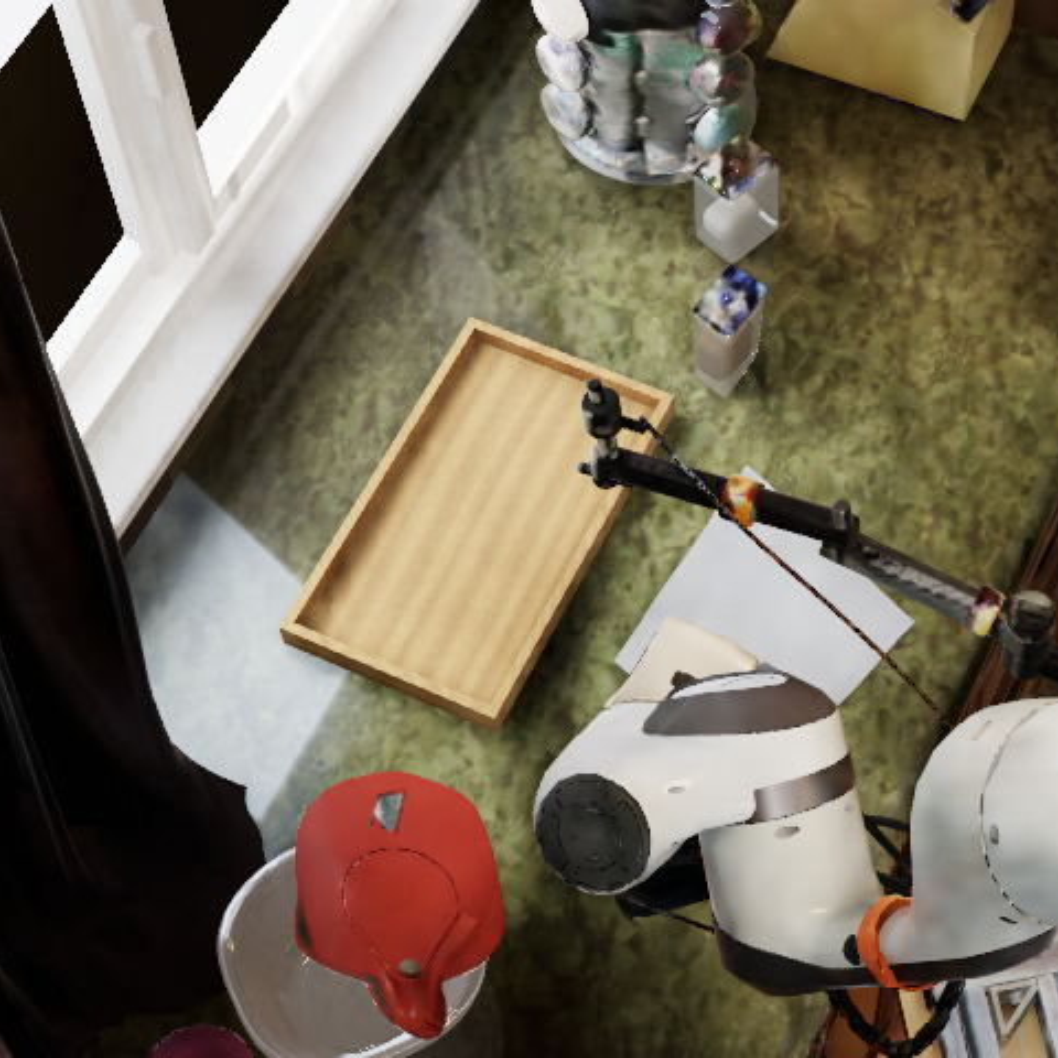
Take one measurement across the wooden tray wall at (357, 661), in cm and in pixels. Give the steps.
Physical span: about 16.4 cm
Edge pixels: (289, 633), (484, 715)
Span in pixels = sqrt((484 - 289)^2 + (715 - 633)^2) = 212 px
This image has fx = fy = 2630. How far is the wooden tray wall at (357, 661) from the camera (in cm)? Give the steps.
Distance = focal length * physical span / span in pixels = 2630 * 16.4 / 212 = 203.5 cm
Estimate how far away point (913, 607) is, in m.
1.987
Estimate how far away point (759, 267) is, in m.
2.150
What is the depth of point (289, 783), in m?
1.918
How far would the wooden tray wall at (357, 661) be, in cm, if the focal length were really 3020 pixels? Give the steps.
Distance = focal length * physical span / span in pixels = 3020 * 16.4 / 212 = 233.6 cm
